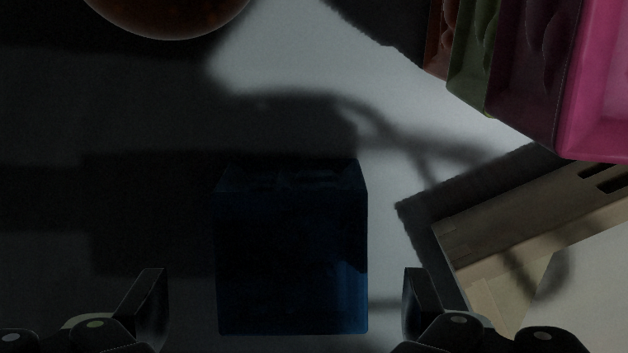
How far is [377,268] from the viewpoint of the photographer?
0.29 metres

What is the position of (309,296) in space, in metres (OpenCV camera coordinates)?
(-0.001, 0.043, 0.243)

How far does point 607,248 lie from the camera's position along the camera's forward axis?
0.29 m

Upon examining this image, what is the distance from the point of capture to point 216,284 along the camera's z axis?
0.24 meters

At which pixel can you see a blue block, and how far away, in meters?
(279,253), 0.237 meters

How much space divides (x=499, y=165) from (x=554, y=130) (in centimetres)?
16.7

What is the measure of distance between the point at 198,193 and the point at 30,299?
0.292 feet

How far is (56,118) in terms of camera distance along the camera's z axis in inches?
10.92

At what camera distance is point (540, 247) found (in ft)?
0.77

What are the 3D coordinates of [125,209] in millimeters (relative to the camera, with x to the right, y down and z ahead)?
(-79, 14, 287)

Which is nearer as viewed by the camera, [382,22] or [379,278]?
[382,22]

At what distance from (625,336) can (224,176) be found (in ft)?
0.61

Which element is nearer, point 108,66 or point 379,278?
point 108,66

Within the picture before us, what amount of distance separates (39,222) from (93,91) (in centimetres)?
6.1

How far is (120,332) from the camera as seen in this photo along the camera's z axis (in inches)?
6.14

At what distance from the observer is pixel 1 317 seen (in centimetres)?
29.9

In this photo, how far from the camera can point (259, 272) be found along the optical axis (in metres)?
0.24
